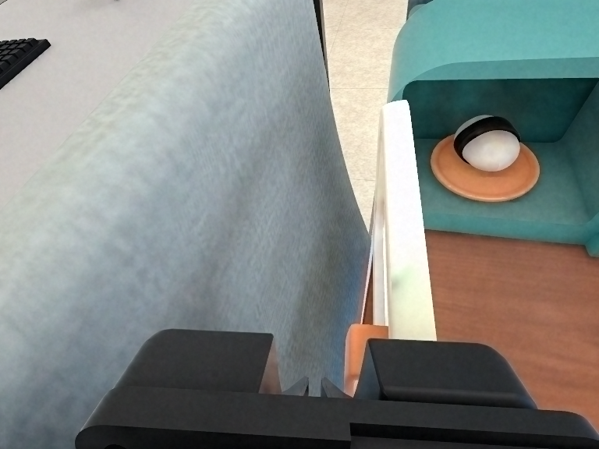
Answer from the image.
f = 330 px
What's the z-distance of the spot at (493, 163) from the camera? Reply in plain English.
The spot at (493, 163) appears at a camera distance of 0.238 m.

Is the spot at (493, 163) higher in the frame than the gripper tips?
Yes.

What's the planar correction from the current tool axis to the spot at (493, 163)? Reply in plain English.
Relative to where the gripper currently aims, the spot at (493, 163) lies 0.126 m to the right and 0.072 m up.

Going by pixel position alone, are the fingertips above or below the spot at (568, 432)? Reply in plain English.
In the photo, the fingertips are above the spot at (568, 432).

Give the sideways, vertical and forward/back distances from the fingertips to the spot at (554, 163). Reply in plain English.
For the jaws to reach the spot at (554, 163), they need to travel 0.195 m to the right, 0.064 m up and 0.174 m forward.

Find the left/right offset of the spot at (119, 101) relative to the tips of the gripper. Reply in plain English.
In the left-right direction, the spot at (119, 101) is displaced from the claw by 0.068 m to the left.

